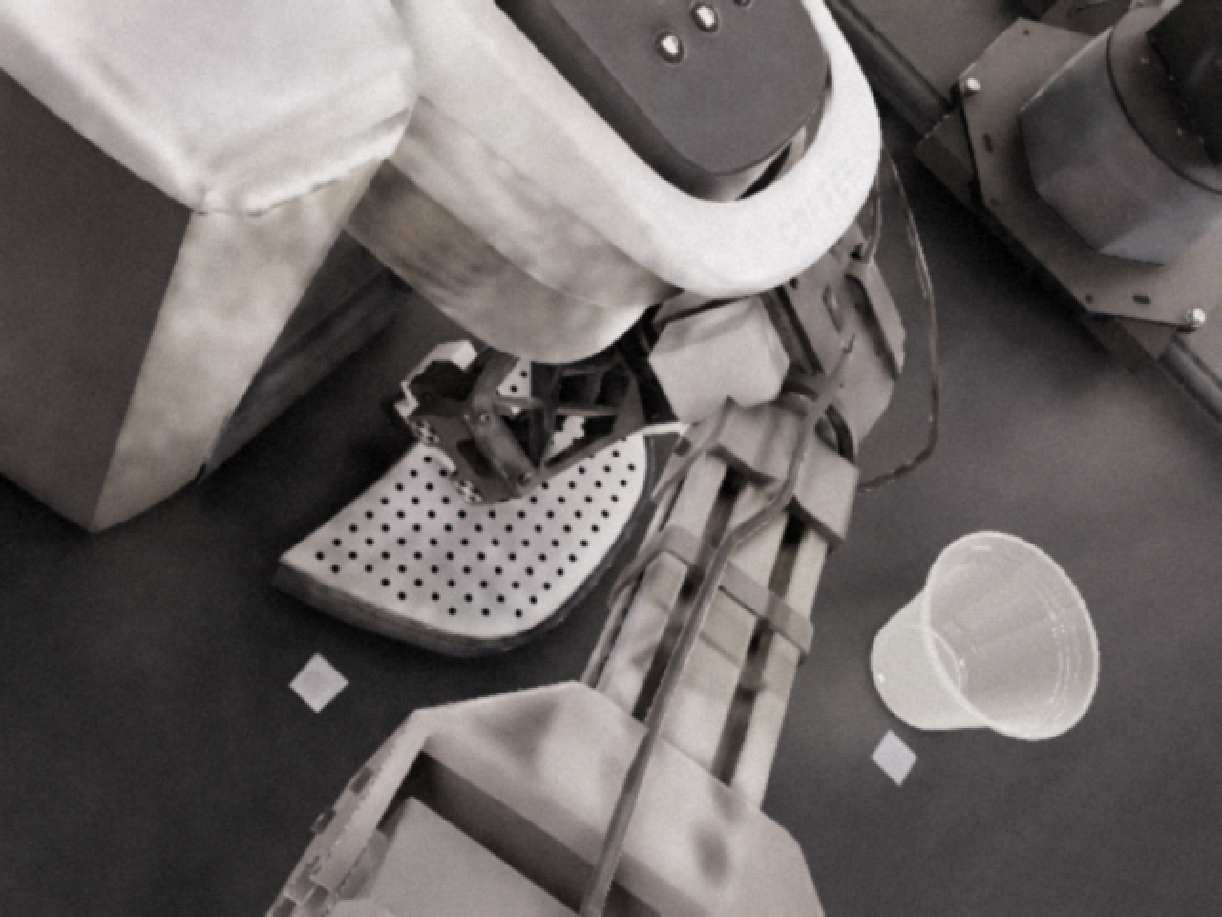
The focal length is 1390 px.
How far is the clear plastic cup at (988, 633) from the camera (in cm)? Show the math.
Real size ≈ 9.6 cm
Edges: (886, 623), (1097, 644)
Size in the image = √((1097 − 886)² + (644 − 623)²) = 212 px
Distance = focal length × real size / size in the image = 1390 × 9.6 / 212 = 62.9 cm
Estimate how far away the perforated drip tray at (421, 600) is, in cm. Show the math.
Real size ≈ 13.8 cm
Edges: (298, 542), (618, 536)
Size in the image = √((618 − 298)² + (542 − 536)²) = 320 px
Distance = focal length × real size / size in the image = 1390 × 13.8 / 320 = 59.9 cm
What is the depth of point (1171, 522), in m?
0.80
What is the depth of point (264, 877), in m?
0.53
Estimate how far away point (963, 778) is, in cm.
67.2
